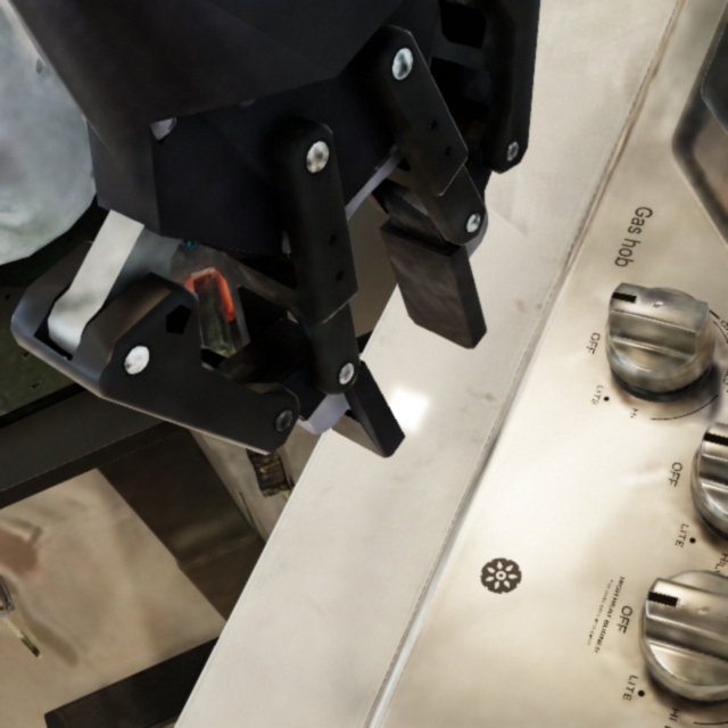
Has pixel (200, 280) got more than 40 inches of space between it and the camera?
No
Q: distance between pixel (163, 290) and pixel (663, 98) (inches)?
15.8
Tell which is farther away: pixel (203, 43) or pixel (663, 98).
pixel (663, 98)
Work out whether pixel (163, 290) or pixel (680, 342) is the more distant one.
pixel (680, 342)
